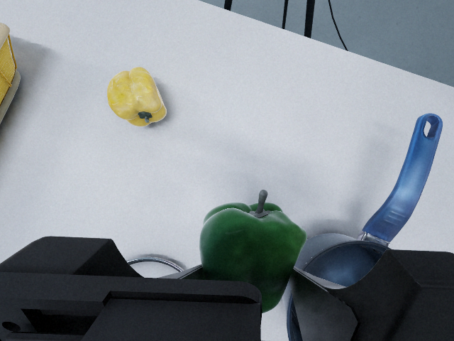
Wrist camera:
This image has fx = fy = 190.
<question>Estimate the left/right move needed to align the gripper with the yellow bell pepper at x=138, y=95. In cm, please.</question>
<answer>Left: 15.3 cm</answer>
<question>Is the yellow bell pepper at x=138, y=95 beyond where the jaws end up after a 10 cm advance along their pointing direction? Yes or no?</question>
<answer>Yes</answer>
<question>Given the wrist camera frame, should the end effector be moved up or down to point directly at the yellow bell pepper at x=138, y=95?</question>
<answer>Up</answer>
